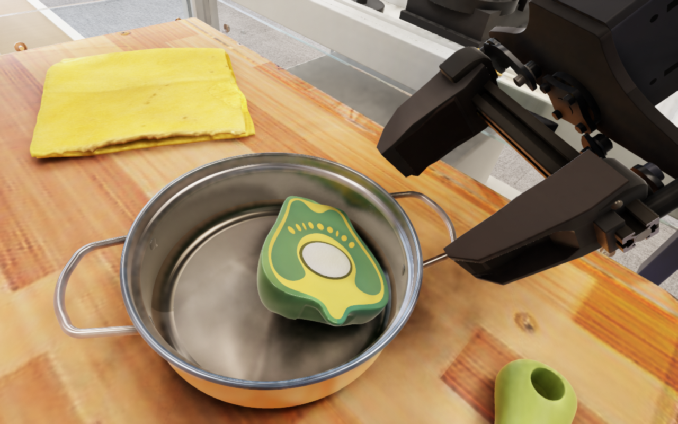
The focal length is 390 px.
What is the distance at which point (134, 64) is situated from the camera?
0.860ft

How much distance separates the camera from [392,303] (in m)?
0.15

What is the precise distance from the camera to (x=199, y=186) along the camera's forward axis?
0.516 feet

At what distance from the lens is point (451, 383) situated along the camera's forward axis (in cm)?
13.8

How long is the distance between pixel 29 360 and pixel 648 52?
0.21 m

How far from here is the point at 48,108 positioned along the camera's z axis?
21.4 centimetres

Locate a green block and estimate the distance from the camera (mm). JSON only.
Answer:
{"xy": [322, 270], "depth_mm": 135}

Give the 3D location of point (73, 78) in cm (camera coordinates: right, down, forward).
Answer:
(-16.1, -8.1, 23.7)

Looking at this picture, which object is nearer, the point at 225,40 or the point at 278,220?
the point at 278,220

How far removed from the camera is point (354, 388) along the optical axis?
0.436ft

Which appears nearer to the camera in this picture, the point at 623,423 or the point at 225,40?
the point at 623,423

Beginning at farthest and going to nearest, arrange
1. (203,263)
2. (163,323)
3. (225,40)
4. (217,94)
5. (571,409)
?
(225,40), (217,94), (203,263), (163,323), (571,409)

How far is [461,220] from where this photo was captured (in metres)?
0.20

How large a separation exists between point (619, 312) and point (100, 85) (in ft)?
0.99

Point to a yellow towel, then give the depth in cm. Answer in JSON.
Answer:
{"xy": [137, 96], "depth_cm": 23.6}

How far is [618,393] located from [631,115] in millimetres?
100

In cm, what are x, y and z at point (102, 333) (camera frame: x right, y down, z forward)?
(-6.7, 3.4, 11.1)

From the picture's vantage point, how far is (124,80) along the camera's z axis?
246 millimetres

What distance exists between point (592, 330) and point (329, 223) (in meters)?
0.12
